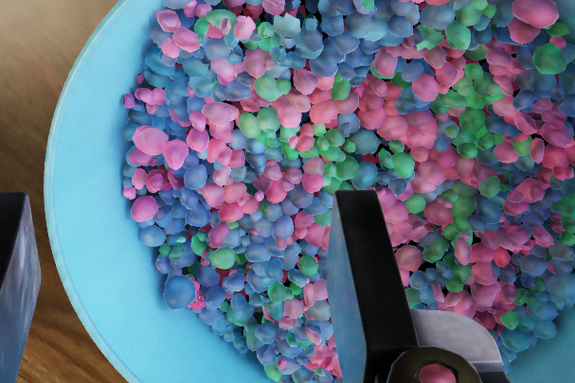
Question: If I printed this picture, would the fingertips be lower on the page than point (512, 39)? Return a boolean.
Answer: true

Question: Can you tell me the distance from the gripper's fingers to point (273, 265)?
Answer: about 0.121 meters

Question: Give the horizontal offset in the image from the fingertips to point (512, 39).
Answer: right: 0.086 meters

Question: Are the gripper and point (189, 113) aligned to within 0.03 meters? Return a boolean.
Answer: false

